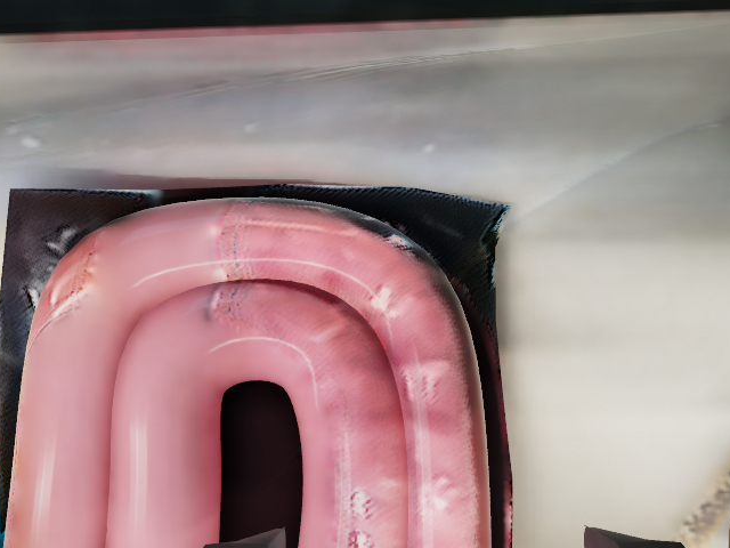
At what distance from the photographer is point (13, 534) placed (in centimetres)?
23.2

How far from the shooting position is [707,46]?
0.665 feet

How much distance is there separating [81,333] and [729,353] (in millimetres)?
173

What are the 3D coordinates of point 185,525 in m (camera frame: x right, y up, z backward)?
(-0.041, -0.058, -0.235)

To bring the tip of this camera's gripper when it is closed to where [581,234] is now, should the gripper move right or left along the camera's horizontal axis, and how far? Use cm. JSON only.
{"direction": "right", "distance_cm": 4.4}

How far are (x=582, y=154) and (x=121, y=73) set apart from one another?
0.383 feet

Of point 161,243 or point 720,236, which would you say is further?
point 720,236

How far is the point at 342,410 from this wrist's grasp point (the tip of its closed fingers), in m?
0.036

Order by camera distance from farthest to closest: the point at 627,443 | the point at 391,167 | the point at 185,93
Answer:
the point at 627,443
the point at 391,167
the point at 185,93

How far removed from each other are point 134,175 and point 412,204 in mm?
74

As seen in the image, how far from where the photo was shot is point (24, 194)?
0.252 m

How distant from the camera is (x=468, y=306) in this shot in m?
0.271

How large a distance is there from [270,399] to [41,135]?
89mm

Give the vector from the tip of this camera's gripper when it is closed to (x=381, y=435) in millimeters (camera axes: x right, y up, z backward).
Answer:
(-11, 21, -14)

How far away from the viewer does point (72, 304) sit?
0.239 metres

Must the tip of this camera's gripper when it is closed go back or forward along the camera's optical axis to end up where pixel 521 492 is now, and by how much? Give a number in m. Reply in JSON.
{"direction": "forward", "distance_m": 0.064}

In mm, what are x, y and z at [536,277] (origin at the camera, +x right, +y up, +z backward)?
(47, -1, -281)

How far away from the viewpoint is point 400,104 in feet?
0.811

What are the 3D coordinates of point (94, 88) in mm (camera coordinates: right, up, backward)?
(-63, 43, -237)

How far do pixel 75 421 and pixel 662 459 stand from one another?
161 mm

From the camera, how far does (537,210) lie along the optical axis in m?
0.274

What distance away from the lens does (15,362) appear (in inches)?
10.01

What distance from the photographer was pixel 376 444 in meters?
0.243

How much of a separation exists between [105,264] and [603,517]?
0.517 feet

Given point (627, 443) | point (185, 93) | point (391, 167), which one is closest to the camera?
point (185, 93)
